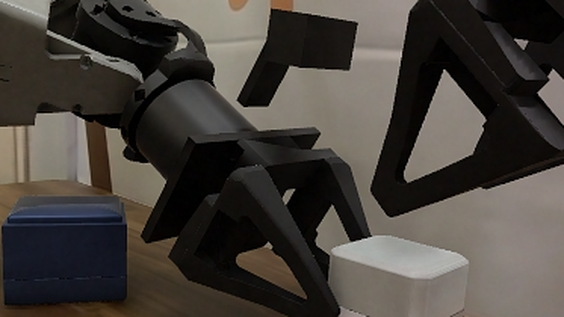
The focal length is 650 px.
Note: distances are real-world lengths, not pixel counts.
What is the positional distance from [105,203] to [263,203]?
5.56 inches

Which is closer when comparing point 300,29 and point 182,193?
point 300,29

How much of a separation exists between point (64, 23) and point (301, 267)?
246mm

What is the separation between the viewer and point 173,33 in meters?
0.40

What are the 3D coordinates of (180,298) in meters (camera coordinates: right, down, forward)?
(-0.062, 0.086, 0.392)

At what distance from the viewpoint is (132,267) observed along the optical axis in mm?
442

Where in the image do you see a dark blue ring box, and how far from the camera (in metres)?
[92,266], 0.371 metres

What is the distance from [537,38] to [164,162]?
7.80 inches

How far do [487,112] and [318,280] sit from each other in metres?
0.12

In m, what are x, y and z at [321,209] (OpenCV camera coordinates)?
(0.022, 0.028, 0.356)

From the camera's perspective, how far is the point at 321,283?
28.9 centimetres

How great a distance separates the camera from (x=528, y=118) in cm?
18.7

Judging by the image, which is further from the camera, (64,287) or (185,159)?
(64,287)

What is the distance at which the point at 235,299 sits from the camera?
39.4 centimetres

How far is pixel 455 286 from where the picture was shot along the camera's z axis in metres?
0.28

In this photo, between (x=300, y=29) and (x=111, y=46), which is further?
(x=111, y=46)

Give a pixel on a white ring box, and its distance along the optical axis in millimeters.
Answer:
[399,304], 268 millimeters

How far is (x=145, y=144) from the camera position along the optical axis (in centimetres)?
35.9

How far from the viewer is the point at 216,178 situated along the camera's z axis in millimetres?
334
